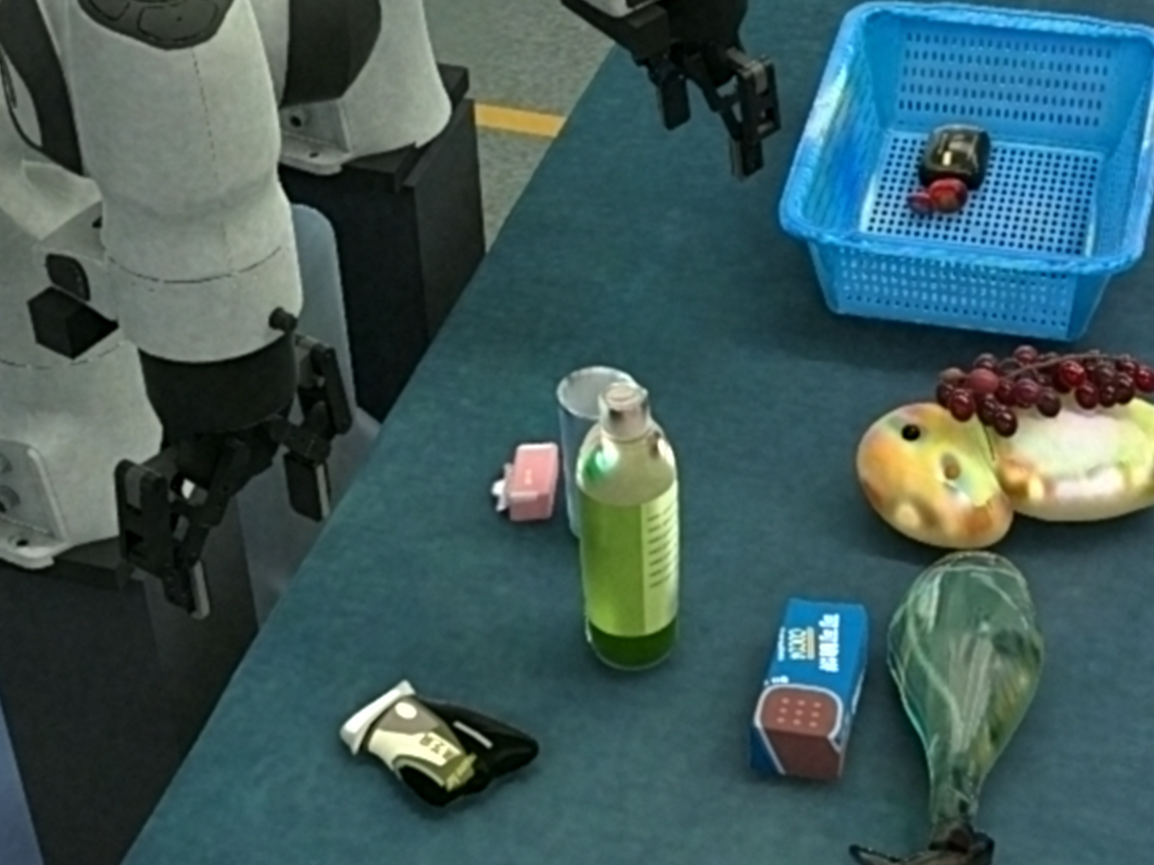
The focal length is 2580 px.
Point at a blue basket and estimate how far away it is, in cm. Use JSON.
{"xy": [1138, 56], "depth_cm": 207.4}
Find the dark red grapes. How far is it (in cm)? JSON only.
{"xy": [1081, 378], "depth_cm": 172.9}
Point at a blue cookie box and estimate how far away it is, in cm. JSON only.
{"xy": [825, 654], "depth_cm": 162.8}
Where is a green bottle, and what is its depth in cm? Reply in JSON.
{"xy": [638, 593], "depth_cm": 162.1}
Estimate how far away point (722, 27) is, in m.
1.729
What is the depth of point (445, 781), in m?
1.572
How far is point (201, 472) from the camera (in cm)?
126.4
